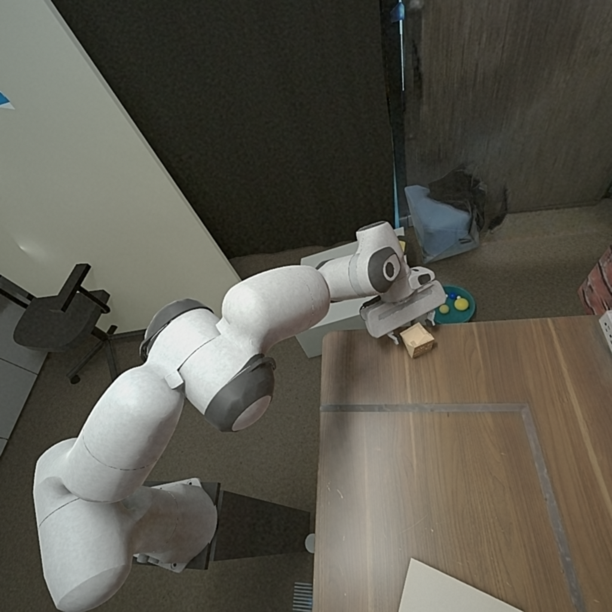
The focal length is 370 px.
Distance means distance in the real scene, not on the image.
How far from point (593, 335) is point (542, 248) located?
4.350 feet

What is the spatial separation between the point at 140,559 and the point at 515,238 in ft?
7.15

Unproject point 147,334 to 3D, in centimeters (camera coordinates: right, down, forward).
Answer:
(-22.6, 4.1, 52.3)

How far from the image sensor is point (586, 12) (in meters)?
1.30

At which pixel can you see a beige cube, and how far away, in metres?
(415, 338), 0.890 metres

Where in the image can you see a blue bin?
[453, 229]

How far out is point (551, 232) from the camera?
2003mm

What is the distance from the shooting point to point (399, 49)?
55.57 inches

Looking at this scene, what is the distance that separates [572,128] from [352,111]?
1032 millimetres

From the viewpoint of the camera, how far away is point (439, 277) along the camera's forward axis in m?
2.04

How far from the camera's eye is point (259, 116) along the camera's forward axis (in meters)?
1.61

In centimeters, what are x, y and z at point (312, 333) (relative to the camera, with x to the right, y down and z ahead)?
(3.3, 13.1, 176.5)

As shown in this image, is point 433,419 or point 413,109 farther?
point 413,109

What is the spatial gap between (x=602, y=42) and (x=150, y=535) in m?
2.10

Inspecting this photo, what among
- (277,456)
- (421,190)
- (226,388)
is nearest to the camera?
(226,388)

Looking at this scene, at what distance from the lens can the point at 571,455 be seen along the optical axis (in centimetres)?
74.0

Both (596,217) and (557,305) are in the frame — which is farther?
(596,217)

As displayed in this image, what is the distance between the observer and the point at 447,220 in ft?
5.78

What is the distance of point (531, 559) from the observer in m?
0.67
